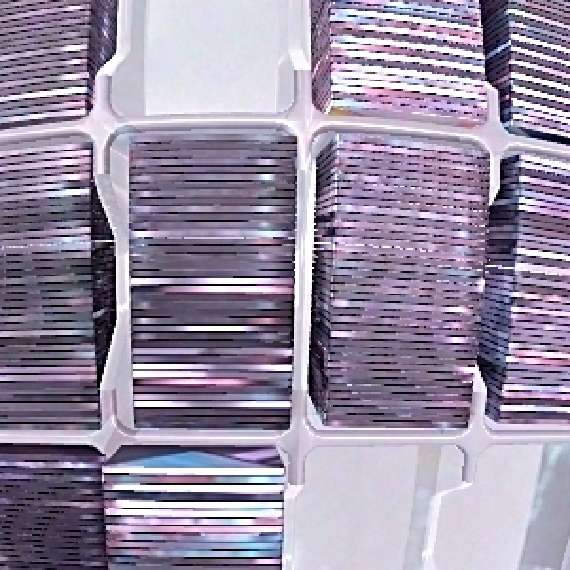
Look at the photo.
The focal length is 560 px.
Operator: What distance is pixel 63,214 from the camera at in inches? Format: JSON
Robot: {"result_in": 6.2}
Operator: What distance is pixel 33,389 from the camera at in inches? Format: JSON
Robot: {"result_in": 6.3}
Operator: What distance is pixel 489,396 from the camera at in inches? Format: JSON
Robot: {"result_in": 7.2}
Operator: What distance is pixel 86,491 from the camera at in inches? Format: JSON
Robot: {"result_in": 6.5}
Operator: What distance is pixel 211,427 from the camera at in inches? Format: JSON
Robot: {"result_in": 6.5}
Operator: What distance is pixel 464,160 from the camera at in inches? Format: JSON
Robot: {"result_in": 6.5}
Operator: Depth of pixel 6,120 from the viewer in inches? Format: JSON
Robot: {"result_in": 6.0}
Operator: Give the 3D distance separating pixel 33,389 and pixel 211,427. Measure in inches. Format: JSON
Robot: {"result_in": 2.3}
